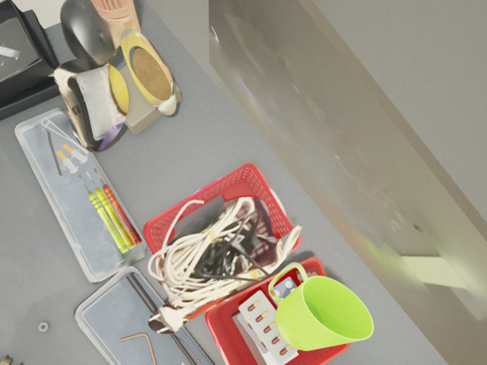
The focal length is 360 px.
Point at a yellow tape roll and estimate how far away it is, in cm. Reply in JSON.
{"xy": [151, 75], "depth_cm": 51.4}
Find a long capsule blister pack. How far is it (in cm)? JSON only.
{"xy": [258, 302], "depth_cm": 47.3}
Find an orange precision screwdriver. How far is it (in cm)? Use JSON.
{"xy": [133, 234], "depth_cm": 49.6}
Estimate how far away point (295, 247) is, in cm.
47.1
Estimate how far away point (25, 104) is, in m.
0.514
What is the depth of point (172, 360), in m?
0.481
